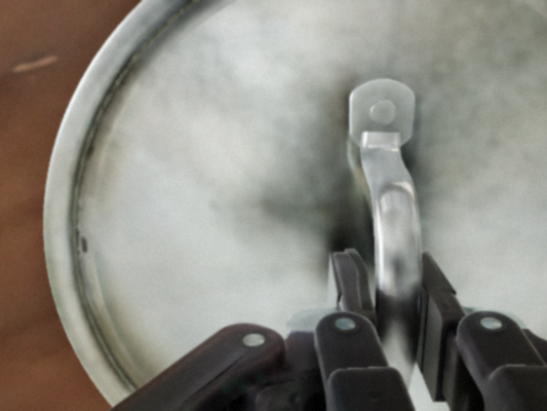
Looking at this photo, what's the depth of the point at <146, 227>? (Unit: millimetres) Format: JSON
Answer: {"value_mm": 188}
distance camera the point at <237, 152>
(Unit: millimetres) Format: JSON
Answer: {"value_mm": 178}
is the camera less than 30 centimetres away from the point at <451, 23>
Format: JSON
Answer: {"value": true}
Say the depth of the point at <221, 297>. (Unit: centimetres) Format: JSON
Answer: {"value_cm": 19.2}
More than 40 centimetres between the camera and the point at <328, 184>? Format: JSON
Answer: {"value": false}
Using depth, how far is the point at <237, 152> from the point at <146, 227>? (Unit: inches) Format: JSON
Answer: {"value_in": 1.4}
